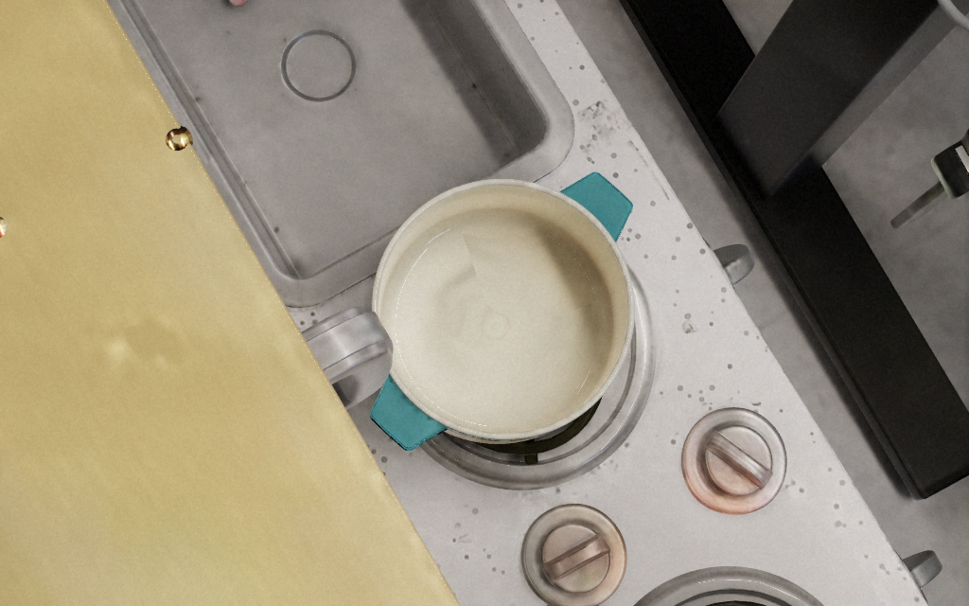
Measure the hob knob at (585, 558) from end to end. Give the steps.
Real span ≈ 3.5 cm
Opposite edges: (539, 558), (610, 558)
Span in pixels = 610 - 539 = 71 px
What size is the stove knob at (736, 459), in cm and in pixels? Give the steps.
Real span ≈ 3.6 cm
Opposite edges: (726, 427), (749, 495)
Span in pixels = √((749 - 726)² + (495 - 427)²) = 72 px
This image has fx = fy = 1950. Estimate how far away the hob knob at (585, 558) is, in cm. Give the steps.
Distance from the camera = focal length · real span / span in pixels = 1950 · 3.5 / 71 = 96.1 cm
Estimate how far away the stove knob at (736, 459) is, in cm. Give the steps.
Distance from the camera = focal length · real span / span in pixels = 1950 · 3.6 / 72 = 97.5 cm
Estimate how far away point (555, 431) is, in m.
0.978
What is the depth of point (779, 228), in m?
1.556
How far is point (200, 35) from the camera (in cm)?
107.7
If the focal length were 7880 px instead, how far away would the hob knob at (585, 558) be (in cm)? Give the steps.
Distance from the camera = focal length · real span / span in pixels = 7880 · 3.5 / 71 = 388.5 cm
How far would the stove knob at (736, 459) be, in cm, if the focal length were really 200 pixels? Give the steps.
Distance from the camera = focal length · real span / span in pixels = 200 · 3.6 / 72 = 10.0 cm
